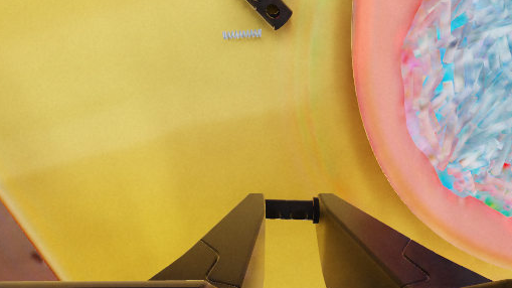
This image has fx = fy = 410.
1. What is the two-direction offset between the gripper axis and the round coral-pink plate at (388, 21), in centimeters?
right 2.8 centimetres / up 4.9 centimetres
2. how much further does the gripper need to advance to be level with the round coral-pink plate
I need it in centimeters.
1.7 centimetres
